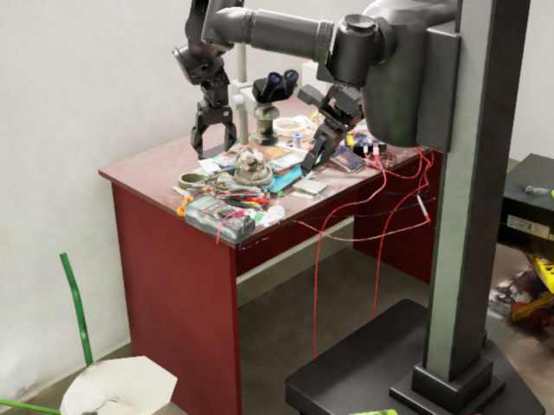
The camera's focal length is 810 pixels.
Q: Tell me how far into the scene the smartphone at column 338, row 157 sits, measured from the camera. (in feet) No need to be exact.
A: 8
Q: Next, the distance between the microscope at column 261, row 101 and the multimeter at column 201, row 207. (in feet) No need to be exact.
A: 1
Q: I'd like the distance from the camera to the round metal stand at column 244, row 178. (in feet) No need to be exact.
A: 7
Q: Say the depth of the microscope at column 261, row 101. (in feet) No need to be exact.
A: 7
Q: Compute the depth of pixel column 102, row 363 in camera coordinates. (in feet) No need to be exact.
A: 7
